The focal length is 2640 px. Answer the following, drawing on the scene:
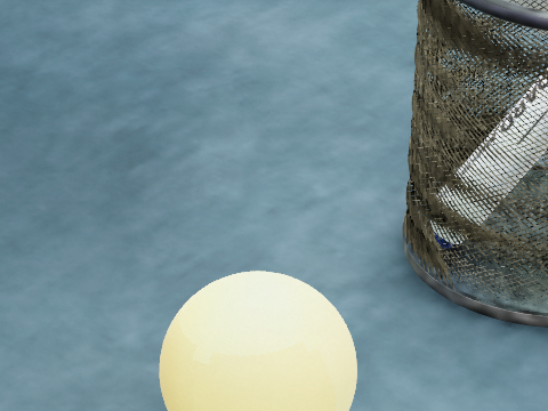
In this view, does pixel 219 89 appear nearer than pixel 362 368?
No

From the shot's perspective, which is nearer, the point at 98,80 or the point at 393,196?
the point at 393,196

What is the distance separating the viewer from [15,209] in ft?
2.52

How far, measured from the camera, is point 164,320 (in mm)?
726

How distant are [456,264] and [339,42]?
136 mm

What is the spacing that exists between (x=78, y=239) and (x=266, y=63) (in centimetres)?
12.0

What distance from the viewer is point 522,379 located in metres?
0.71

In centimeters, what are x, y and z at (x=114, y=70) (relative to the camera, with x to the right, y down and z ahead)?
(-5.1, -4.3, 84.1)

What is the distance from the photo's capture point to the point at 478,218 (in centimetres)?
74.5

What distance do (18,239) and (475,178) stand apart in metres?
0.13

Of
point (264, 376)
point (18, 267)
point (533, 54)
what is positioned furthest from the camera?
point (18, 267)

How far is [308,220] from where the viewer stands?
0.77 metres

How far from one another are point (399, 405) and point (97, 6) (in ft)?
0.77

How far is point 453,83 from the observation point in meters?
0.71

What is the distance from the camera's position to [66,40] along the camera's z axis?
33.70 inches

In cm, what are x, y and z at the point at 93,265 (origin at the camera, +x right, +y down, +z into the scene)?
(-5.1, 1.7, 74.7)

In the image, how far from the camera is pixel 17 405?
69.0 cm
